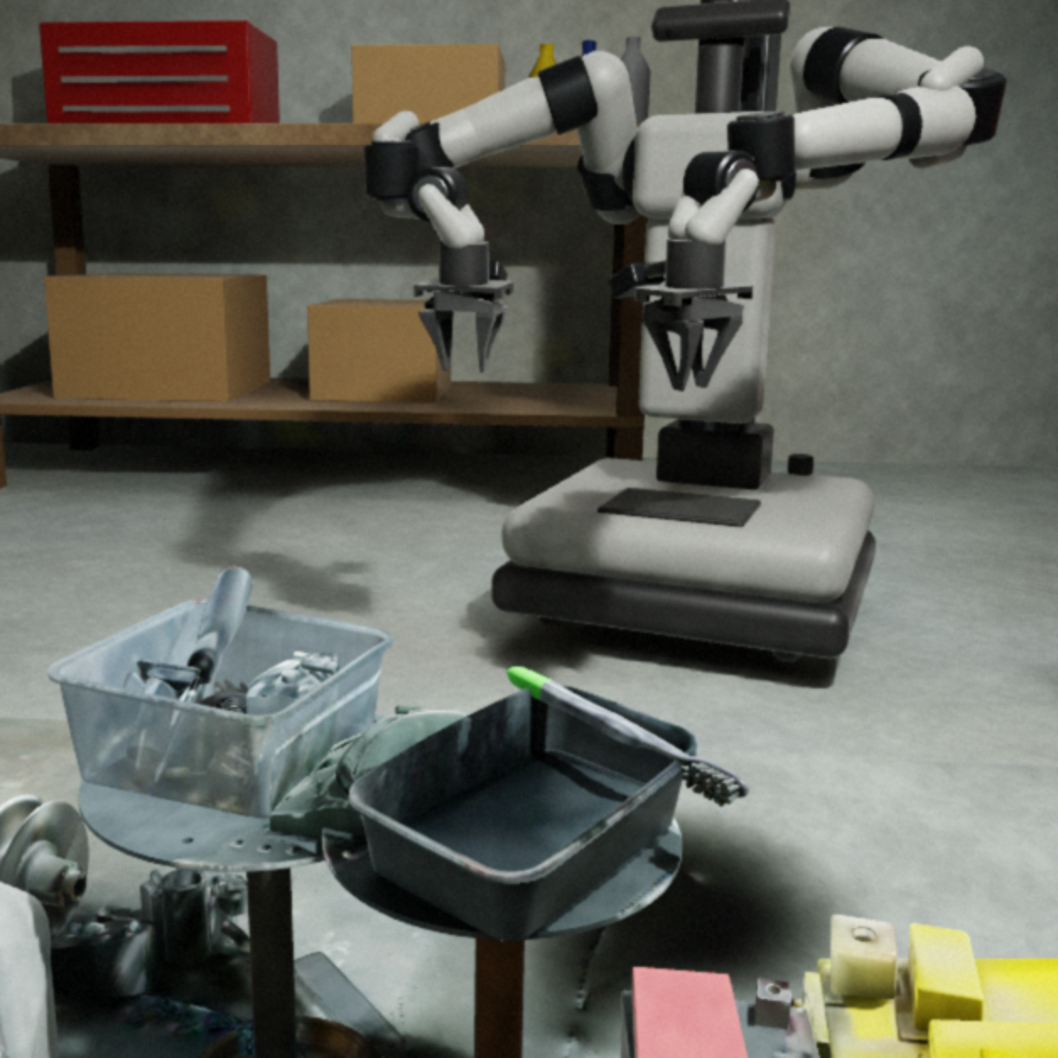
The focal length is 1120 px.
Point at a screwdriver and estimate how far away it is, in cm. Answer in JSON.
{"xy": [233, 588], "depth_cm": 76.3}
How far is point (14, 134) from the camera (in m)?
2.369
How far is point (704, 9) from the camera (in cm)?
148.2
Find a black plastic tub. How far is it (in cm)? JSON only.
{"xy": [512, 810], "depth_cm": 59.7}
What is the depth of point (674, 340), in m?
1.573
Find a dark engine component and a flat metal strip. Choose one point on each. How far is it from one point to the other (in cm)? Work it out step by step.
Dark engine component: pixel (75, 954), depth ≈ 84.3 cm
Flat metal strip: pixel (361, 1014), depth ≈ 83.6 cm
Difference in the image plane ≈ 22.1 cm
Depth difference = 84.3 − 83.6 = 0.7 cm
Distance = √(difference in the image plane² + depth difference²) = √(22.1² + 0.7²) = 22.1 cm
